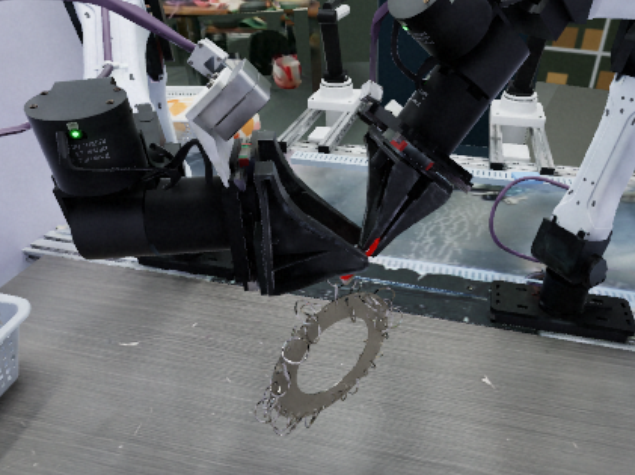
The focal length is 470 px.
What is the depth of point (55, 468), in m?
0.519
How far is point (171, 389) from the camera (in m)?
0.606
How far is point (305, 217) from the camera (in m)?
0.340
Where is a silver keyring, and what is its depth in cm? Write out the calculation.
Pixel: (281, 401)
Endpoints: (279, 435), (360, 291)
Size in the image = √((360 - 279)² + (435 - 291)²) = 165 px
True size ≈ 15.2 cm
Distance = focal length · true size / size in the image = 470 · 15.2 / 165 = 43.3 cm
